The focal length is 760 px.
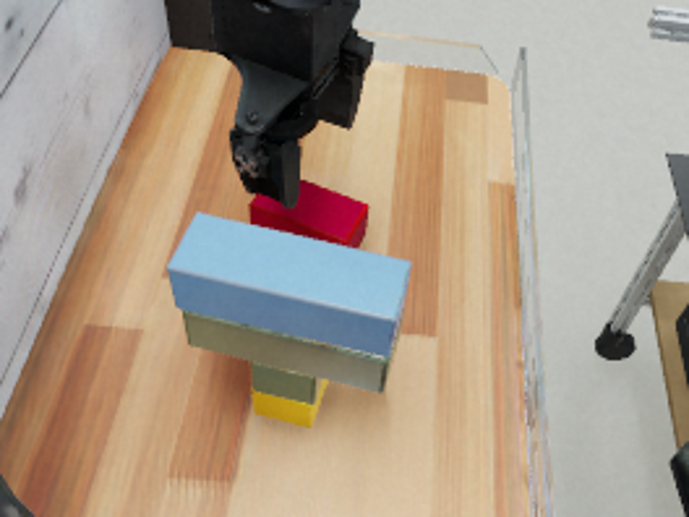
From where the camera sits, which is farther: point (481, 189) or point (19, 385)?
point (481, 189)

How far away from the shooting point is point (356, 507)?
14.45 inches

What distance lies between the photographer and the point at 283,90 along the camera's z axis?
324 mm

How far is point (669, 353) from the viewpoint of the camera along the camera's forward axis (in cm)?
83.3

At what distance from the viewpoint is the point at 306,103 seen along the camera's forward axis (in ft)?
1.091

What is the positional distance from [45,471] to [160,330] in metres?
0.080

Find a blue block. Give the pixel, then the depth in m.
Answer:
[298, 301], 0.296 m

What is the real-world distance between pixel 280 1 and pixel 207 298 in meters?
0.119

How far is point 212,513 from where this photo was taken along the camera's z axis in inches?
14.40

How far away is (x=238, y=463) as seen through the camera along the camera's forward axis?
378 mm

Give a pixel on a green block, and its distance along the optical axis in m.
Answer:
[246, 345], 0.334 m

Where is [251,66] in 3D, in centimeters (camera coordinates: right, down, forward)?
(-3.9, -8.3, 33.1)

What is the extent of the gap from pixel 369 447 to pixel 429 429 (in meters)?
0.031

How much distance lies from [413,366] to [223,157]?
0.182 meters

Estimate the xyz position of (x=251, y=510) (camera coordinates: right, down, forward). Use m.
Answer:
(-0.039, 0.111, 0.366)

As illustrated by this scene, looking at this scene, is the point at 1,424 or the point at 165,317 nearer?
the point at 1,424

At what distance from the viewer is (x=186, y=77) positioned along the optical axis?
0.530 m

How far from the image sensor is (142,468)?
377 millimetres

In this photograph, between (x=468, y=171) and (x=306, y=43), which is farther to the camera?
(x=468, y=171)

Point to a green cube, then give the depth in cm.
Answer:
[306, 390], 35.4 cm
